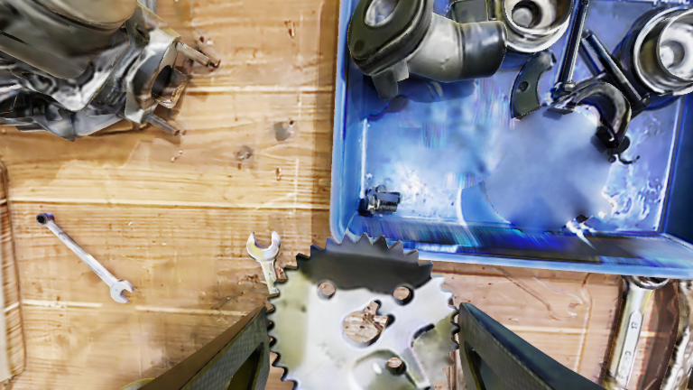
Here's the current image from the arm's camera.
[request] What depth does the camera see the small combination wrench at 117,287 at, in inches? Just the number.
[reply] 8.4
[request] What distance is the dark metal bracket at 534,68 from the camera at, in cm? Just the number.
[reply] 17.7
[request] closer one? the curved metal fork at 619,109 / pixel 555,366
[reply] pixel 555,366
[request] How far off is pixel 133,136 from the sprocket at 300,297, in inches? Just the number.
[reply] 8.8
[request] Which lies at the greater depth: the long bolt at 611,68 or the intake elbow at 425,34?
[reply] long bolt
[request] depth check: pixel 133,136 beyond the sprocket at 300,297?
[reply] yes
